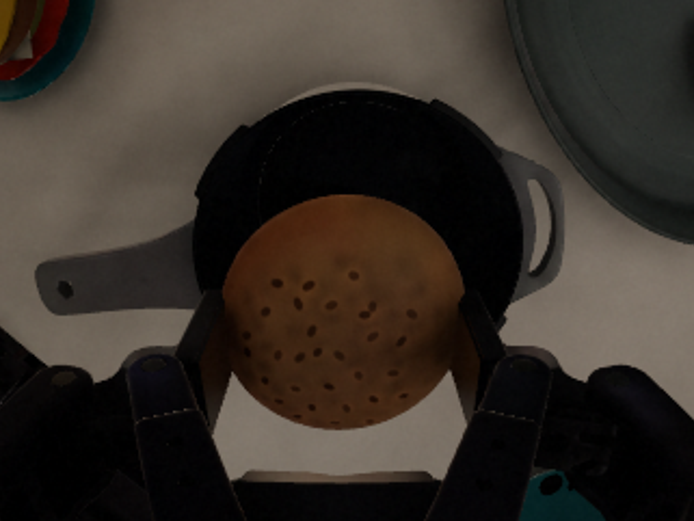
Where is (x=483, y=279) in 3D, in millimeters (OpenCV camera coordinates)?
(54, 8, 217)

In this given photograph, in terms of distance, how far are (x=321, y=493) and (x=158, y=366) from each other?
0.146 ft

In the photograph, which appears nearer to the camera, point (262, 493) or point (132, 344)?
point (262, 493)

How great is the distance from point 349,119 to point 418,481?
0.192 meters

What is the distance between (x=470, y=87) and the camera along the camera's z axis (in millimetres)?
241

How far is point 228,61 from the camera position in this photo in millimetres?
236

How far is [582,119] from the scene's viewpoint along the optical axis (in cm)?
23.7

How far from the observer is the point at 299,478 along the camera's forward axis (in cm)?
8.2

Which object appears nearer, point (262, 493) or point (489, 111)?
point (262, 493)

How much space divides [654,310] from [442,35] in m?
0.194

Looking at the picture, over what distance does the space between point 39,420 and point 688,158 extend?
0.289m

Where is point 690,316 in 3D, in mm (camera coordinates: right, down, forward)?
(206, 35, 288)

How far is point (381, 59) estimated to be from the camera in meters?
0.237

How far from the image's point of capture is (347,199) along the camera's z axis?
13.4 cm

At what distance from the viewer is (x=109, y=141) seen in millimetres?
249

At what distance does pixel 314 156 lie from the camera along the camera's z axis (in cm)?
25.3

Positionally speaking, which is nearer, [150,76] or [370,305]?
[370,305]

